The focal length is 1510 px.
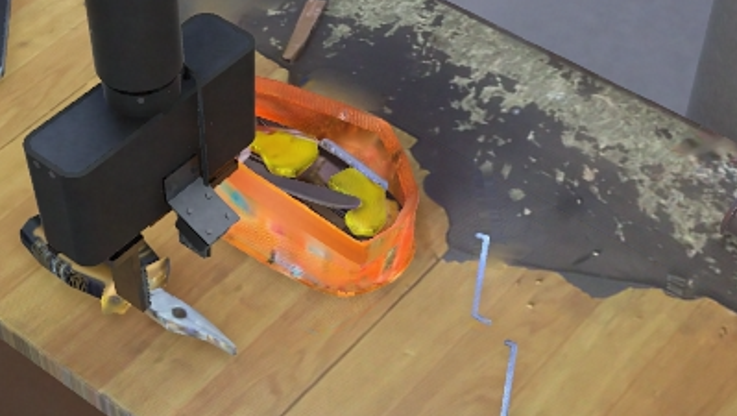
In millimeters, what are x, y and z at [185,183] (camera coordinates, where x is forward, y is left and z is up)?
(855, 104, 14)

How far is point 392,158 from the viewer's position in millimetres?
1024

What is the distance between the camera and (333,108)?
104.7 cm

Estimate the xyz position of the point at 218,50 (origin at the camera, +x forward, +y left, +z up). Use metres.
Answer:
(0.847, 0.084, 0.088)

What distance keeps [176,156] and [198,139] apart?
0.059 ft

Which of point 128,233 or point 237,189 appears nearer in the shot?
point 128,233

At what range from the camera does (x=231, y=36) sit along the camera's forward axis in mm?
856

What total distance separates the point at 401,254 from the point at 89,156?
26.6cm

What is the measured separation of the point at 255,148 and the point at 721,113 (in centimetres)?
50.5

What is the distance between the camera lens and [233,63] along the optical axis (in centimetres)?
84.0

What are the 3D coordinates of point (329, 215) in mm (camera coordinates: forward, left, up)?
(1009, 26, -5)

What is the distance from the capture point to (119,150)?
0.791 metres

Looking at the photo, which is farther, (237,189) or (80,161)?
(237,189)

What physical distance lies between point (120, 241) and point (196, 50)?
0.376ft

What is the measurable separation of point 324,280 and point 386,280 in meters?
0.042

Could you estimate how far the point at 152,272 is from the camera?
97.1cm

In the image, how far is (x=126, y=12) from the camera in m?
0.753

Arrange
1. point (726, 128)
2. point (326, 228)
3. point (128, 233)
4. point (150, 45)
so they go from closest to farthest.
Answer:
point (150, 45) → point (128, 233) → point (326, 228) → point (726, 128)

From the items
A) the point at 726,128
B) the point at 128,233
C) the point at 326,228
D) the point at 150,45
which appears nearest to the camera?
the point at 150,45

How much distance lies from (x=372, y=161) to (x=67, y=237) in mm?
292

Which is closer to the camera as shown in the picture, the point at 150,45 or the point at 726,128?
the point at 150,45

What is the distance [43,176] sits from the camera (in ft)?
2.597

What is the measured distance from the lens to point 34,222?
1001 mm
